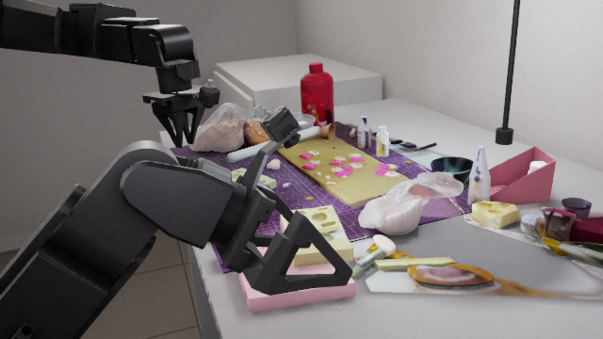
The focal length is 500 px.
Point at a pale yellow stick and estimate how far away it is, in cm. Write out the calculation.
Pixel: (425, 262)
Endpoints: (374, 265), (454, 261)
Span in the image = √((454 - 374)² + (265 - 261)²) = 80 px
Physical span ≈ 10.4 cm
Distance from the camera = focal length × physical span / span in the image = 500 × 10.4 / 80 = 65.0 cm
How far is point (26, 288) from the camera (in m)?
0.370
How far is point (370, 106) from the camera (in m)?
1.479
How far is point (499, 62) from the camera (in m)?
1.154
